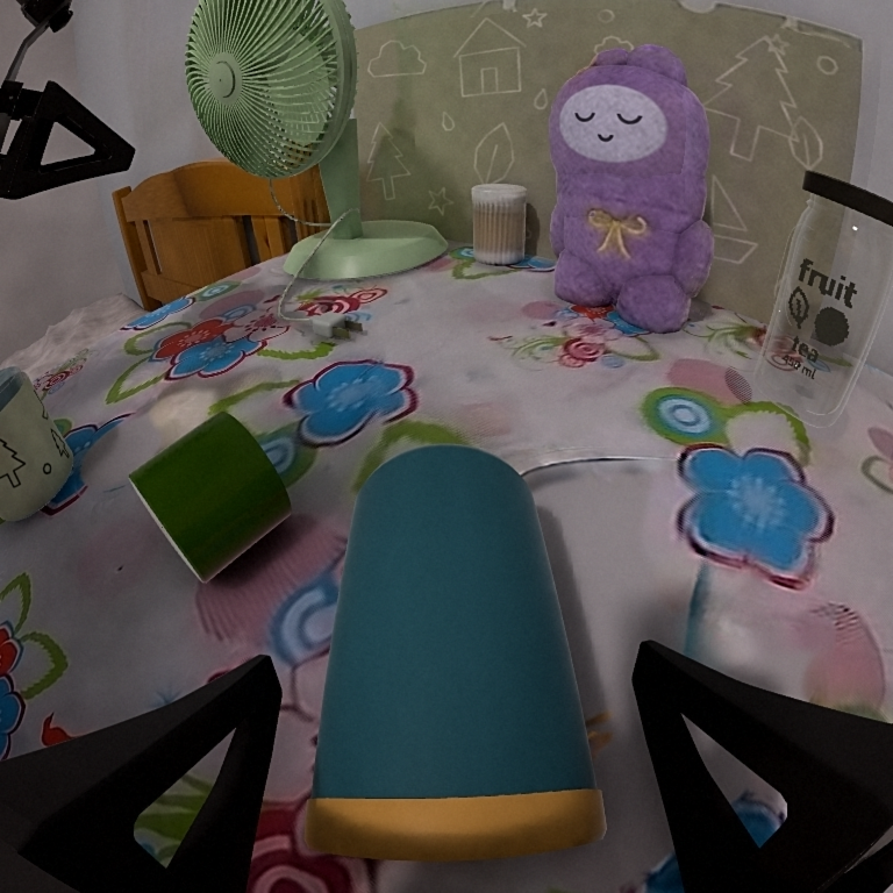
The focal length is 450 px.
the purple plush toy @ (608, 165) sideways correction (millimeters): 112 to the right
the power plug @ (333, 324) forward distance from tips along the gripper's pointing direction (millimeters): 240
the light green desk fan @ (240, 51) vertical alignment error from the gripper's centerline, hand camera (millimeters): 322 up
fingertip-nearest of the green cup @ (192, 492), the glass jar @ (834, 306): green cup
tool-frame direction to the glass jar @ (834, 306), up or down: up
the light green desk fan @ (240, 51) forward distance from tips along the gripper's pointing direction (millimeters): 239
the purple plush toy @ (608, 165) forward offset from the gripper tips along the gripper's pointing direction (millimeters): 226
